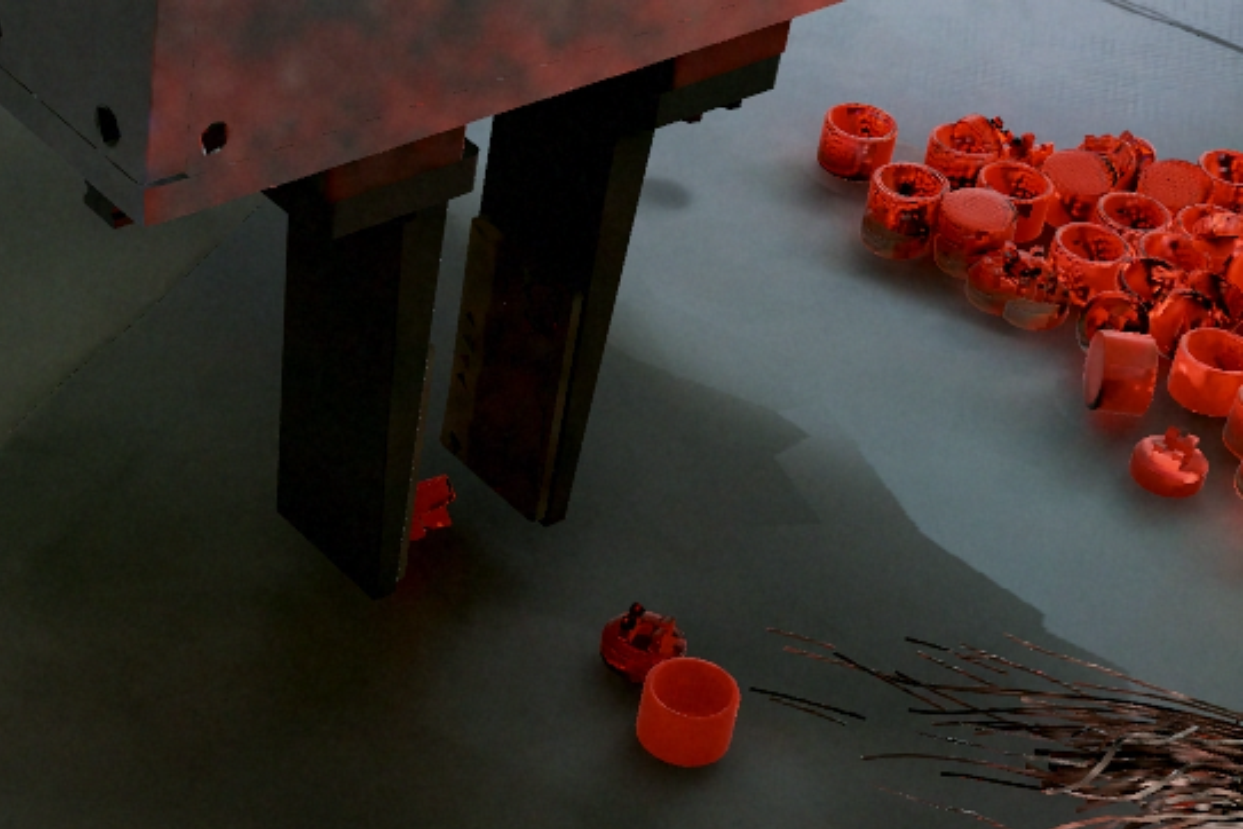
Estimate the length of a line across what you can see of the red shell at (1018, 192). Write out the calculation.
Real span ≈ 1.5 cm
Endpoints: (998, 162), (1041, 226)
Span in pixels = √((1041 - 998)² + (226 - 162)²) = 77 px
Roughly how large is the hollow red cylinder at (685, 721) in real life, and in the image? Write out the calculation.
Real span ≈ 1.7 cm
Endpoints: (677, 764), (698, 659)
Span in pixels = √((698 - 677)² + (764 - 659)²) = 107 px
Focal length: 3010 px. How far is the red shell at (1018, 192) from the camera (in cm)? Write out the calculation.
Depth = focal length · real span / span in pixels = 3010 · 1.5 / 77 = 58.6 cm
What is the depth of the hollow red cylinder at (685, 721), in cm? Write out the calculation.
Depth = focal length · real span / span in pixels = 3010 · 1.7 / 107 = 47.8 cm
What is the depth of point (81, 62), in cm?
36.8
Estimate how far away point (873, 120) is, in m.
0.591
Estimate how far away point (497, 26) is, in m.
0.392
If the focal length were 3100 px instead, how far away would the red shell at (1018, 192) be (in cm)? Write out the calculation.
Depth = focal length · real span / span in pixels = 3100 · 1.5 / 77 = 60.4 cm
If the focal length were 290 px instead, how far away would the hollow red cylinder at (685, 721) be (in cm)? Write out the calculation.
Depth = focal length · real span / span in pixels = 290 · 1.7 / 107 = 4.6 cm
